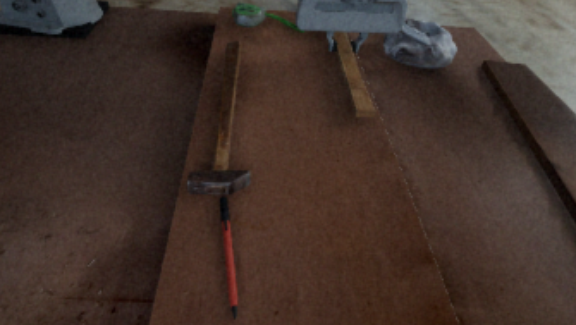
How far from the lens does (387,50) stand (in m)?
0.821

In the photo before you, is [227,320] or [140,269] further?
[140,269]

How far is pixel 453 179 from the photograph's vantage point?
0.574 m

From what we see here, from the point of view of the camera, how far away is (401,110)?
2.270ft

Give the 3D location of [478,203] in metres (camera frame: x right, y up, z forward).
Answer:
(0.275, -0.059, 0.543)

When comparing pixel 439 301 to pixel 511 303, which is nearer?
pixel 439 301

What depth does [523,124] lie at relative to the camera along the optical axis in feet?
2.198

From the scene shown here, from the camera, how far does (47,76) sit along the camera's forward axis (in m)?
0.671

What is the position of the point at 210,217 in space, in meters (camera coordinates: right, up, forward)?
(-0.093, -0.065, 0.430)

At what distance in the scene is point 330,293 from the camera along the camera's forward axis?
0.380m

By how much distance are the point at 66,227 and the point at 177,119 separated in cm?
24.8

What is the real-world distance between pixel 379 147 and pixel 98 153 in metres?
0.426

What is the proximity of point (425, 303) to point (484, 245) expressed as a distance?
0.163 m

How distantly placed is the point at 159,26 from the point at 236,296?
72.5 centimetres

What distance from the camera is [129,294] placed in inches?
15.57

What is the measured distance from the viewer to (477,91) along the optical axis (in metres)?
0.765

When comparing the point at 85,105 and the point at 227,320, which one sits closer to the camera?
the point at 227,320
